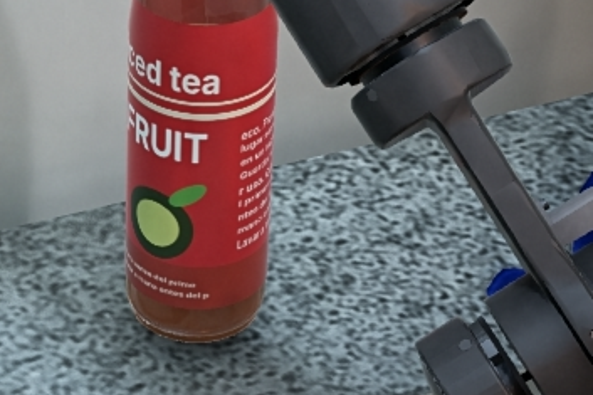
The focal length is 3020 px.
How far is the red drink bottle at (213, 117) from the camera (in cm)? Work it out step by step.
True span ≈ 6.0 cm
Endpoints: (127, 116), (273, 119)
Span in pixels = √((273 − 127)² + (119 − 116)²) = 146 px
Distance from the camera = focal length × true span / span in pixels = 3020 × 6.0 / 146 = 124.1 cm
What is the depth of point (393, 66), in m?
0.96
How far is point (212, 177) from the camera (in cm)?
124.4
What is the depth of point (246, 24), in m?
1.21
